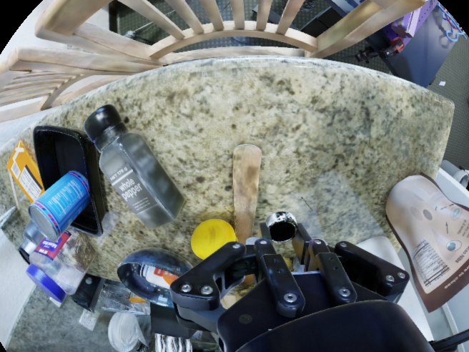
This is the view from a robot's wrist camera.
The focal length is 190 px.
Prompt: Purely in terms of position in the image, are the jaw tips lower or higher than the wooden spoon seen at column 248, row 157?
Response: lower

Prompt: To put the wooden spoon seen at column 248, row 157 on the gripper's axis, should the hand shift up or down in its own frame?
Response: up

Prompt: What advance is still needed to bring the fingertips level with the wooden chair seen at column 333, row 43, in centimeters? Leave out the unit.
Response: 16.7

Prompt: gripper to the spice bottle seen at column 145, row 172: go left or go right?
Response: left

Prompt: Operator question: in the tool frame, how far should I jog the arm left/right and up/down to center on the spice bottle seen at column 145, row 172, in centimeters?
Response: left by 15.1 and up by 5.0

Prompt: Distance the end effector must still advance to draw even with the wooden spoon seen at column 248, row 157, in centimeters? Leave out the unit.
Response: 8.1

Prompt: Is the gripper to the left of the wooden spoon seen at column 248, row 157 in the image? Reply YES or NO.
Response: NO

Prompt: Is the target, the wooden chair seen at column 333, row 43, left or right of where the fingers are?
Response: right

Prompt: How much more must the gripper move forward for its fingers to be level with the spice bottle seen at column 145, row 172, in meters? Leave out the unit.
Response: 0.049

